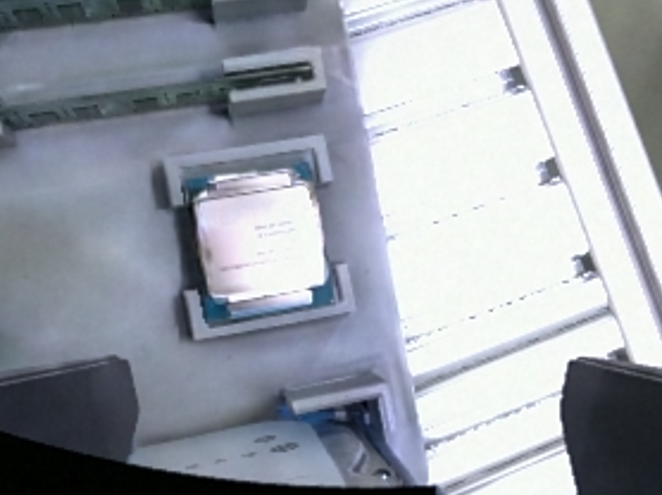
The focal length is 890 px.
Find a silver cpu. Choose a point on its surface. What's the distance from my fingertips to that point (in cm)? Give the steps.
Where the fingertips would meet: at (348, 382), depth ≈ 13.1 cm
Silver cpu: at (279, 234), depth ≈ 31.1 cm
Forward = object depth − fingertip depth = 31.1 − 13.1 = 18.0 cm
Right of the fingertips ≈ -2.8 cm
Down from the fingertips ≈ -2.0 cm
Straight-line distance = √(forward² + right² + down²) = √(18.0² + (-2.8)² + (-2.0)²) = 18.3 cm
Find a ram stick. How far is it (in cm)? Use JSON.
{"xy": [98, 5], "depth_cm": 30.8}
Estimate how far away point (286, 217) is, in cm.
31.2
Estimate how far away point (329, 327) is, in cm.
32.7
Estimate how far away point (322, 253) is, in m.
0.316
